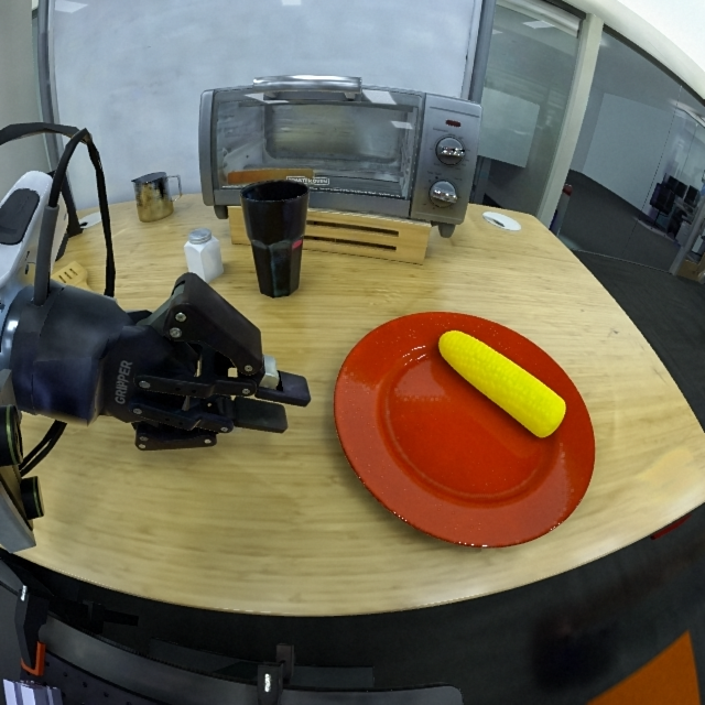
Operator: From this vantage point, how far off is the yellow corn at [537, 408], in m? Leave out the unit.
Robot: 0.275
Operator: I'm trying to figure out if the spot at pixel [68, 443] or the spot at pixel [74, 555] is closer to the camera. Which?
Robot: spot at pixel [74, 555]
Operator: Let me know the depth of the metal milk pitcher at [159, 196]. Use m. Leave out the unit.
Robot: 0.543
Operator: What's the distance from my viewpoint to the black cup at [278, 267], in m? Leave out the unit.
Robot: 0.380
